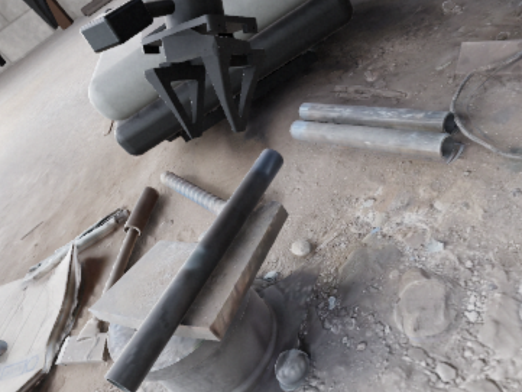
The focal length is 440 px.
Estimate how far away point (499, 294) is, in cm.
39.5
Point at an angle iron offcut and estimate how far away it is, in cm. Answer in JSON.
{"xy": [482, 57], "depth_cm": 60.1}
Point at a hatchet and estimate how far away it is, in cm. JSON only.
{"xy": [91, 343], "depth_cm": 62.0}
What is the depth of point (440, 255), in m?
0.444
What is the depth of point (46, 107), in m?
1.844
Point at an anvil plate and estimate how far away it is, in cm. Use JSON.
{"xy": [201, 316], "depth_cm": 38.2}
